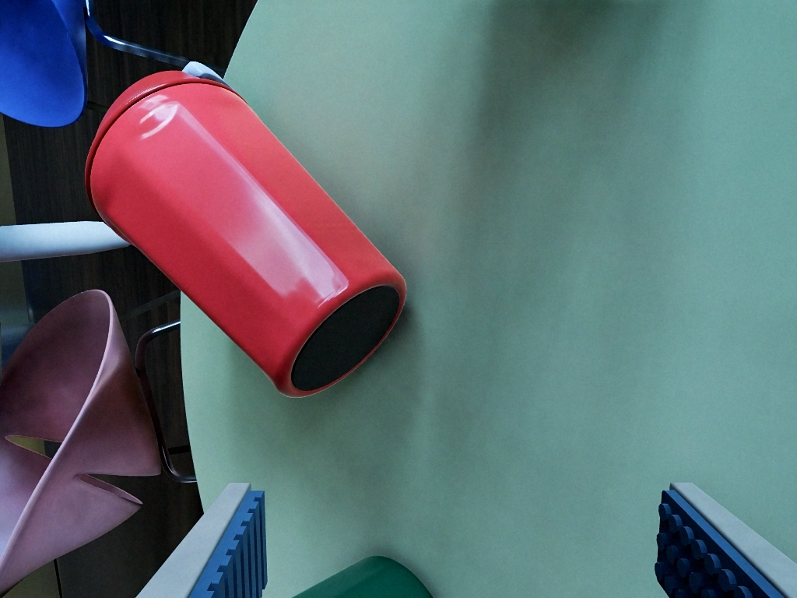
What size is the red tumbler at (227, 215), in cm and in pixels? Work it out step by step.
Actual size ≈ 14.0 cm
Opposite edges: (124, 112), (368, 356)
Apparent size = √((368 − 124)² + (356 − 112)²) = 345 px
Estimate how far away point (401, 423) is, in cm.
25.9
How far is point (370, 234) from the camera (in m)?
0.253
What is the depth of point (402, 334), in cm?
24.9
